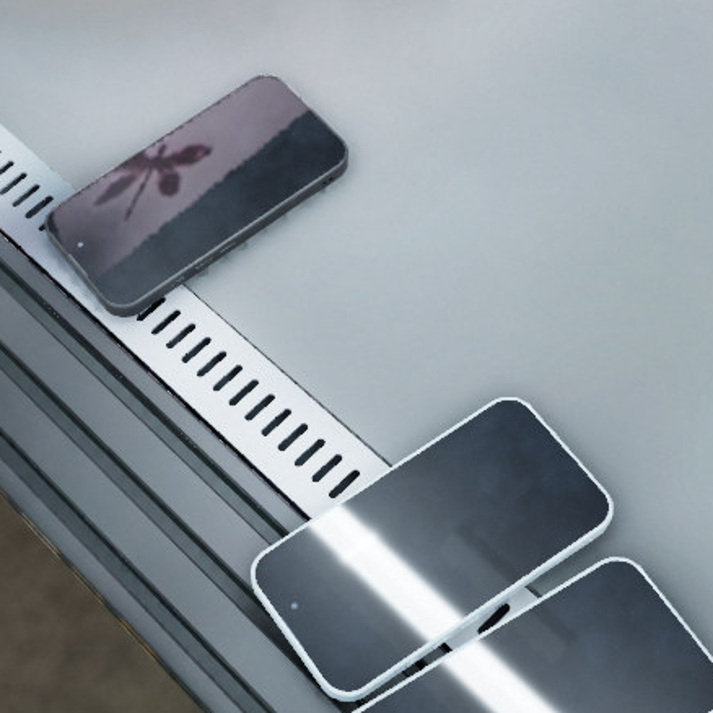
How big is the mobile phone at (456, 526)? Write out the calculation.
True size: about 15.0 cm
Edges: (288, 641), (569, 450)
Apparent size = sqrt((569 - 288)^2 + (641 - 450)^2) = 340 px
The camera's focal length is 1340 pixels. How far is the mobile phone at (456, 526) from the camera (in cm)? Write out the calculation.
Depth = focal length * true size / apparent size = 1340 * 15.0 / 340 = 59.1 cm
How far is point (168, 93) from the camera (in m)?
0.72
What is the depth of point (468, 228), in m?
0.66
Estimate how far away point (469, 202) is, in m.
0.66
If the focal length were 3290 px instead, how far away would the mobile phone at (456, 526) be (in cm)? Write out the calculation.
Depth = focal length * true size / apparent size = 3290 * 15.0 / 340 = 145.1 cm
